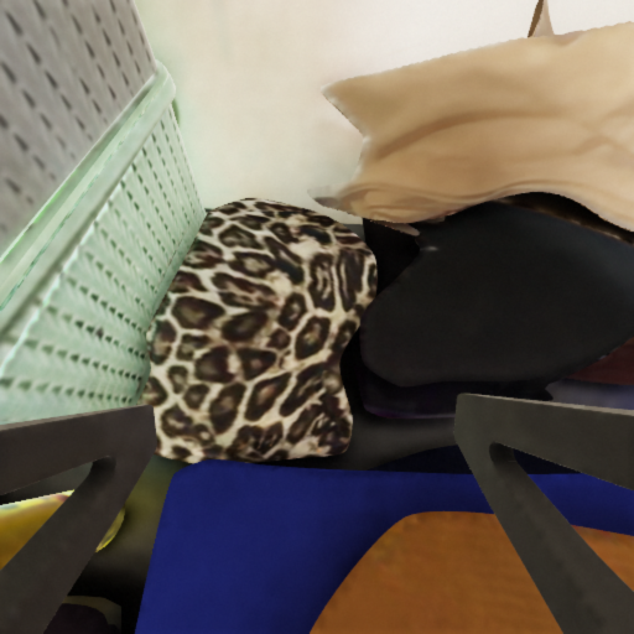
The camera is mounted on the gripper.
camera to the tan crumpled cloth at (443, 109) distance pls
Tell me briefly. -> In camera coordinates, the tan crumpled cloth at (443, 109) has a depth of 5.7 in.
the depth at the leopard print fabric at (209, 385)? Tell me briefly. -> The leopard print fabric at (209, 385) has a depth from the camera of 6.5 in.
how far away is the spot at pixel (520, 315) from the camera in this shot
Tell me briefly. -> Along the camera's viewing axis, the spot at pixel (520, 315) is 5.7 in out.
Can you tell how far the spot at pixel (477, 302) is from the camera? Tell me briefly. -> The distance from the camera to the spot at pixel (477, 302) is 5.9 in.
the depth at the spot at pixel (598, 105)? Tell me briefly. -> The z-distance from the camera to the spot at pixel (598, 105) is 4.9 in.
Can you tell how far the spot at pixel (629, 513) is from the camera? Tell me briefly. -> From where the picture was taken, the spot at pixel (629, 513) is about 4.6 in away.
